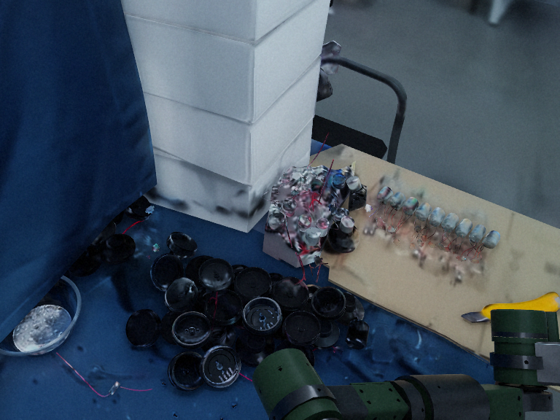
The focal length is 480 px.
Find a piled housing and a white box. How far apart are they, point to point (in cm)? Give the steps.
Piled housing: at (187, 336), depth: about 71.9 cm
White box: at (232, 66), depth: about 64.3 cm
Offset in the image plane: about 38.7 cm
Depth offset = 71.9 - 64.3 = 7.6 cm
Total distance = sqrt(offset in the image plane^2 + depth offset^2) = sqrt(38.7^2 + 7.6^2) = 39.4 cm
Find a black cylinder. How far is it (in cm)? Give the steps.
Location: (356, 335)
Opposite edges: (354, 349), (360, 320)
Apparent span = sqrt((360 - 354)^2 + (349 - 320)^2) = 30 px
Actual span: about 4.6 cm
Distance = focal length * actual span / apparent span = 480 * 4.6 / 30 = 73.6 cm
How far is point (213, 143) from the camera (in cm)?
77.3
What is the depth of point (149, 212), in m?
0.89
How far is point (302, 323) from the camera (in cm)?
74.6
